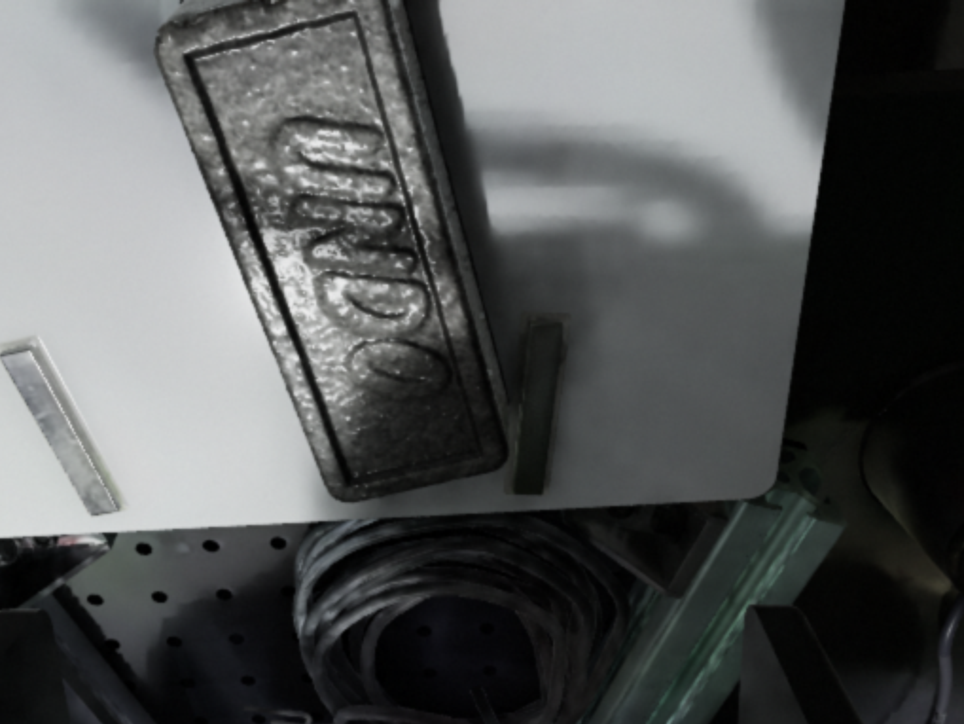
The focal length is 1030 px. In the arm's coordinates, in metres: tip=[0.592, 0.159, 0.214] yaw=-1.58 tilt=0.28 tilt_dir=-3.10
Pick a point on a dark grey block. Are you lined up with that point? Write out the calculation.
Dark grey block: at (347, 321)
Where the gripper would land: (431, 247)
Offset right in the picture ≈ -0.021 m
Offset up in the picture ≈ -0.020 m
Picture right, in the arm's axes = (cos(yaw), sin(yaw)) = (cos(-1.58), sin(-1.58)) = (-0.009, -1.000)
Picture up, in the arm's axes = (-sin(yaw), cos(yaw)) = (1.000, -0.009)
Move = offset right · picture right + offset up · picture up = -0.021 · (-0.009, -1.000) + (-0.020) · (1.000, -0.009) = (-0.020, 0.021) m
Goal = tip + move = (0.592, 0.159) + (-0.020, 0.021) = (0.572, 0.180) m
Distance to move = √((-0.020)² + 0.021²) = 0.029 m
Lined up (within 0.02 m)? 0.029 ≥ 0.02, so no
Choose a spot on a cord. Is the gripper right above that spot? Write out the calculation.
Cord: at (944, 641)
Where the gripper would land: (431, 247)
Offset right in the picture ≈ 0.198 m
Offset up in the picture ≈ -0.206 m
Picture right, in the arm's axes = (cos(yaw), sin(yaw)) = (cos(-1.58), sin(-1.58)) = (-0.009, -1.000)
Picture up, in the arm's axes = (-sin(yaw), cos(yaw)) = (1.000, -0.009)
Move = offset right · picture right + offset up · picture up = 0.198 · (-0.009, -1.000) + (-0.206) · (1.000, -0.009) = (-0.208, -0.196) m
Goal = tip + move = (0.592, 0.159) + (-0.208, -0.196) = (0.384, -0.037) m
Distance to move = √((-0.208)² + (-0.196)²) = 0.286 m
Lined up (within 0.02 m)? 0.286 ≥ 0.02, so no
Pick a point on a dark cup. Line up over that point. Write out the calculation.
Dark cup: at (930, 442)
Where the gripper would land: (431, 247)
Offset right in the picture ≈ 0.161 m
Offset up in the picture ≈ -0.100 m
Picture right, in the arm's axes = (cos(yaw), sin(yaw)) = (cos(-1.58), sin(-1.58)) = (-0.009, -1.000)
Picture up, in the arm's axes = (-sin(yaw), cos(yaw)) = (1.000, -0.009)
Move = offset right · picture right + offset up · picture up = 0.161 · (-0.009, -1.000) + (-0.100) · (1.000, -0.009) = (-0.101, -0.160) m
Goal = tip + move = (0.592, 0.159) + (-0.101, -0.160) = (0.491, -0.001) m
Distance to move = √((-0.101)² + (-0.160)²) = 0.189 m
Lined up before the move (within 0.02 m)? 0.189 ≥ 0.02, so no
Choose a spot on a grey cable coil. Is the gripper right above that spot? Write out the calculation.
Grey cable coil: at (374, 713)
Where the gripper would land: (431, 247)
Offset right in the picture ≈ -0.030 m
Offset up in the picture ≈ -0.218 m
Picture right, in the arm's axes = (cos(yaw), sin(yaw)) = (cos(-1.58), sin(-1.58)) = (-0.009, -1.000)
Picture up, in the arm's axes = (-sin(yaw), cos(yaw)) = (1.000, -0.009)
Move = offset right · picture right + offset up · picture up = -0.030 · (-0.009, -1.000) + (-0.218) · (1.000, -0.009) = (-0.218, 0.032) m
Goal = tip + move = (0.592, 0.159) + (-0.218, 0.032) = (0.374, 0.191) m
Distance to move = √((-0.218)² + 0.032²) = 0.220 m
Lined up (within 0.02 m)? 0.220 ≥ 0.02, so no
